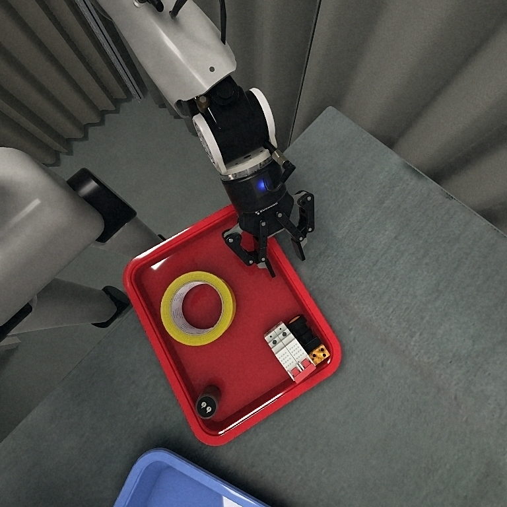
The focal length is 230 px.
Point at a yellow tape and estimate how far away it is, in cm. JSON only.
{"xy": [178, 333], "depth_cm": 33.9}
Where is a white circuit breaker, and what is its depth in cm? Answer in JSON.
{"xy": [300, 361], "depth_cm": 32.2}
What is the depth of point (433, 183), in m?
0.435
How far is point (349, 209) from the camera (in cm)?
42.8
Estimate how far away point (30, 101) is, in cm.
104.0
